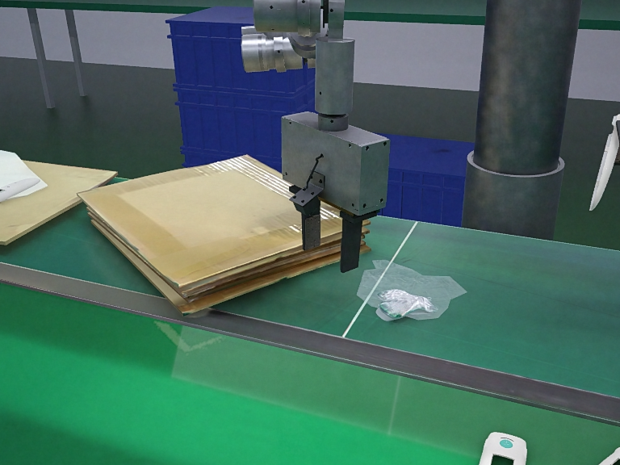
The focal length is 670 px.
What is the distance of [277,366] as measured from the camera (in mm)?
770

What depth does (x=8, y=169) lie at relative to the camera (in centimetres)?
129.8

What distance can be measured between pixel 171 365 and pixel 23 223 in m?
0.46

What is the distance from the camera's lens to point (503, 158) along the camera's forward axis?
3.465 feet

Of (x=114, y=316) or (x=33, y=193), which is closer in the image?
(x=114, y=316)

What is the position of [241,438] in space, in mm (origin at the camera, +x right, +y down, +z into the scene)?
(-68, 206, 666)

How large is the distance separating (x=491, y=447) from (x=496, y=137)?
0.56 meters

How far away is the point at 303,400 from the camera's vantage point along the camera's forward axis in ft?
2.35

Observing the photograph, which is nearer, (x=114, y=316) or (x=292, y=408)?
(x=292, y=408)

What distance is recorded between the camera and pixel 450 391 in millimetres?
723

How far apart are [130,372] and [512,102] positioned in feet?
2.21

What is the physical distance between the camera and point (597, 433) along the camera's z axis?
0.66 m

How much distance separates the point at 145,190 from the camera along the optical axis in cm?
111.9

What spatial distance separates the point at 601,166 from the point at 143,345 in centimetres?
57.4

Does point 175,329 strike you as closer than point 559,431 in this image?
No

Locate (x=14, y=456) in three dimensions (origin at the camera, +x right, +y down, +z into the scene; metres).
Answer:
(-0.288, 0.219, 0.653)

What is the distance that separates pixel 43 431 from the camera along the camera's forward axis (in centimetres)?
68.3

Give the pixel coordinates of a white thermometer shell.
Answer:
(518,450)
